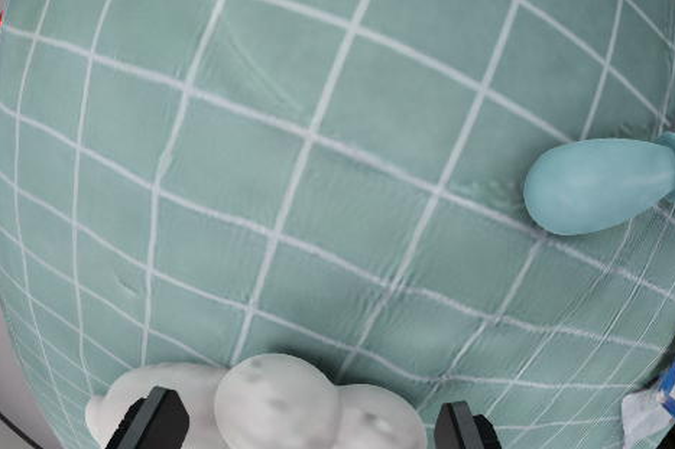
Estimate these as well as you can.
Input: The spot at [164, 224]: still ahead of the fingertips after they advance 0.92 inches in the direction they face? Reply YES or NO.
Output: YES
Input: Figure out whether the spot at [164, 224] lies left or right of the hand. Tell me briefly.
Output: Left, as far as I can tell.
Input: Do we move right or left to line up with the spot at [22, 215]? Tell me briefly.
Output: Looks like left.
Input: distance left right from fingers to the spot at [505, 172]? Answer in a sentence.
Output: It comes to 2.8 inches right.
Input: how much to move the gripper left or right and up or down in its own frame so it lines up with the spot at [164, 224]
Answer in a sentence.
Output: Go 2.2 inches left and 2.1 inches up.
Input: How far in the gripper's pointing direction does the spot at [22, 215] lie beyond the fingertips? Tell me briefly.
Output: Roughly 1.3 inches ahead of the tips.
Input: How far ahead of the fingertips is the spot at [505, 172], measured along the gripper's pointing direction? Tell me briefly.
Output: Roughly 1.5 inches.
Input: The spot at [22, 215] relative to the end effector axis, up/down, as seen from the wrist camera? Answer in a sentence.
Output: I'd say 2.0 inches up.
